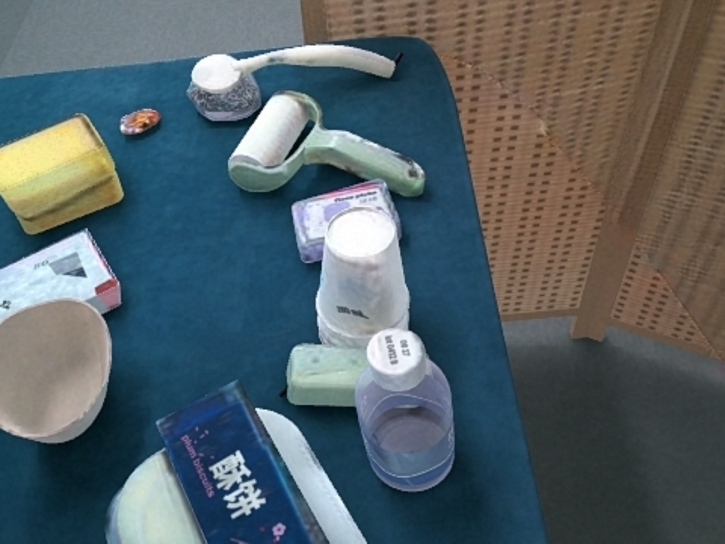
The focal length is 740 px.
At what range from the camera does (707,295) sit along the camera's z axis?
1.259 metres

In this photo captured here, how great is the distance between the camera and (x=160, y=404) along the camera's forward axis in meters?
0.567

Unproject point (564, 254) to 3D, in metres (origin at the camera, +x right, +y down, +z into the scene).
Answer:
(0.344, -0.030, 1.287)

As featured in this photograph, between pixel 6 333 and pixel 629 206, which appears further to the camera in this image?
pixel 629 206

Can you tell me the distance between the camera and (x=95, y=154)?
0.676 meters

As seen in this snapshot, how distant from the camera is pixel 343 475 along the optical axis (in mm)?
521

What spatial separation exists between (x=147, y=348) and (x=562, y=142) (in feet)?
2.376

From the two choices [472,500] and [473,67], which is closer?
[472,500]

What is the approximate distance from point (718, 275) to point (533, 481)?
0.849 meters

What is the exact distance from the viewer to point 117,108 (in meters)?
0.820

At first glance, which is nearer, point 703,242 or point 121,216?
point 121,216

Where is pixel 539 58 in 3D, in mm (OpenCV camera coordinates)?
(231, -279, 981)

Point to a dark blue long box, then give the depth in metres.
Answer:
[222, 469], 0.414 metres

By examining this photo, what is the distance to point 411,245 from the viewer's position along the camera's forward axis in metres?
0.656

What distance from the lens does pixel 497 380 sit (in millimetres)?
563

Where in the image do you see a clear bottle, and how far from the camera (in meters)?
[414,452], 0.462 meters

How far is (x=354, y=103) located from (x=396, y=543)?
0.472m

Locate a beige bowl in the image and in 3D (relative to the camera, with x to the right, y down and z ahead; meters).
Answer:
(35, 390), at (-0.251, 0.091, 0.556)

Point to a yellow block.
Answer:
(35, 160)

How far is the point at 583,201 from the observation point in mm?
1191

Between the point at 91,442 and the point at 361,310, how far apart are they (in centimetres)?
22.8
